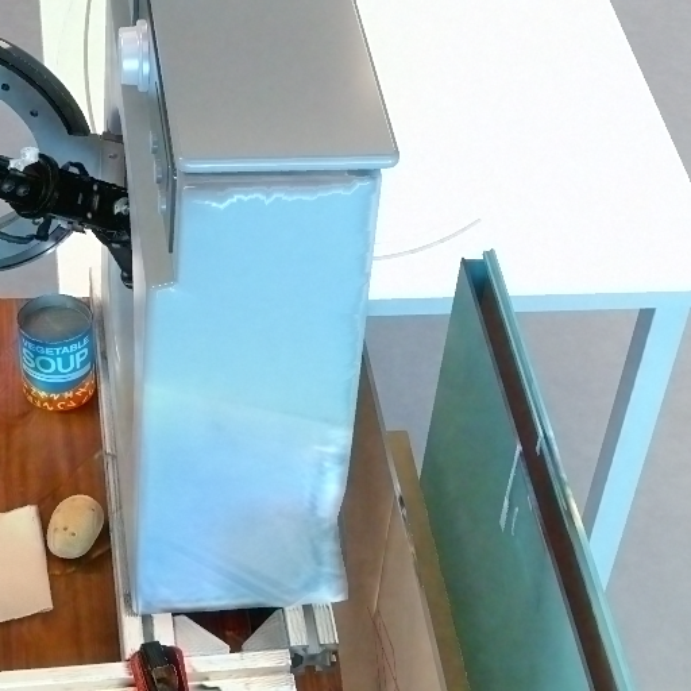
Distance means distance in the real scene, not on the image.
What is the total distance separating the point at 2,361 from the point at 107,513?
0.206 m

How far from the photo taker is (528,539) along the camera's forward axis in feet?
4.745

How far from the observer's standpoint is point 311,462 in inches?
54.60

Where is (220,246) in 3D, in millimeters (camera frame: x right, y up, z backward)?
(-80, 63, -1227)

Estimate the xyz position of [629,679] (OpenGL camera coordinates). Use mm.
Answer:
(192, -226, -1303)

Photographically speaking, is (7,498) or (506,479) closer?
(506,479)

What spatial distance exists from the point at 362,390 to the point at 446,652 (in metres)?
0.230

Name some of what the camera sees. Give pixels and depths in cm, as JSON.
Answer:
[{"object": "beige potato", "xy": [70, 518], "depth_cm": 156.1}, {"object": "tin can", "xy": [57, 383], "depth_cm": 167.0}, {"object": "washing machine dial", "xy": [128, 70], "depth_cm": 133.8}]

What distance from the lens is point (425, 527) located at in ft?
5.546

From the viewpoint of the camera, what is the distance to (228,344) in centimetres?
129.0

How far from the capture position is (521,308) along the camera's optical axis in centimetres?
198.0

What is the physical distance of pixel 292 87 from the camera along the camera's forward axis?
125.2 cm

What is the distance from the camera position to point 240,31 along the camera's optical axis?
1.292m

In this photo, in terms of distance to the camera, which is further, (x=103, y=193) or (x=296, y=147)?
(x=103, y=193)

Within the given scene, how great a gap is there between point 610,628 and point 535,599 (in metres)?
0.107

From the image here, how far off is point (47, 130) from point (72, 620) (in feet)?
1.295

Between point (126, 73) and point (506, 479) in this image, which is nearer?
point (126, 73)

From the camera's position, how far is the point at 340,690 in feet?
4.933
